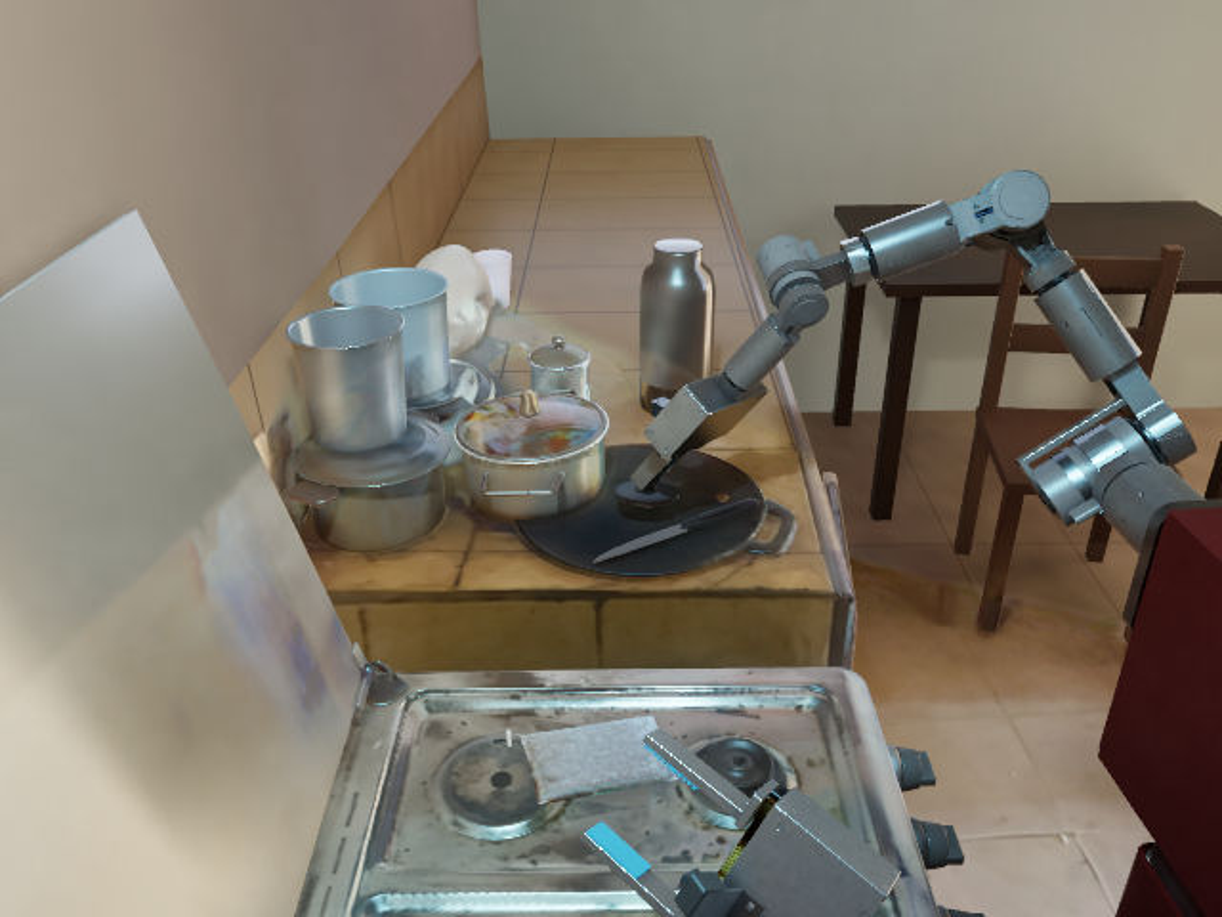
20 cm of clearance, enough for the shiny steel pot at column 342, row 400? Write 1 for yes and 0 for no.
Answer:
1
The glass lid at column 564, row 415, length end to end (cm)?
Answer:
19
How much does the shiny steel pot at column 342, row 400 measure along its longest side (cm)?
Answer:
19
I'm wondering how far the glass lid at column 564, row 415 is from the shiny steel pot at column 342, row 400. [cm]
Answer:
27
